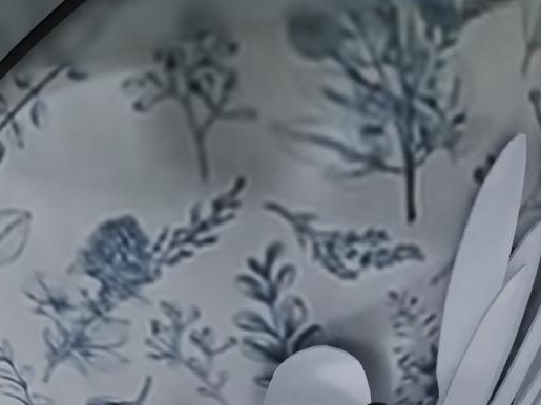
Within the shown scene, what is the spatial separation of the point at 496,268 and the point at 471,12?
0.070 metres

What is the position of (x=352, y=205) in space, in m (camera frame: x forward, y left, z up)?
(0.100, -0.021, -0.001)

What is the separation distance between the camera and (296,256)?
4.07 inches

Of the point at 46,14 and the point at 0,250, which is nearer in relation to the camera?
the point at 46,14

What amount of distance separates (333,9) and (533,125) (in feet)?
0.206

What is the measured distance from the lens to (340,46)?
0.089m

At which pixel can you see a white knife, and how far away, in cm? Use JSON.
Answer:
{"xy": [475, 281], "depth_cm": 10.1}

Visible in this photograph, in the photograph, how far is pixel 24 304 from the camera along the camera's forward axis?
11.0 cm

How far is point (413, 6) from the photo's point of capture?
0.282ft

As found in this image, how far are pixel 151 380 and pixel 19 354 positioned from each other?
0.168ft

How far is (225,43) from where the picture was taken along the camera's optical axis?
0.294ft

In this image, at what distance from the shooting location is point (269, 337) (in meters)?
0.110

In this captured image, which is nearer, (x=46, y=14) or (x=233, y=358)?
(x=46, y=14)

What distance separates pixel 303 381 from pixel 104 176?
8.1cm

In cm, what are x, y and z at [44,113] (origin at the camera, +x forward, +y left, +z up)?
(9.4, 6.1, 2.4)

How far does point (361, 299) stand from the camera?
0.350 feet

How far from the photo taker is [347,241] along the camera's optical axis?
0.102 metres
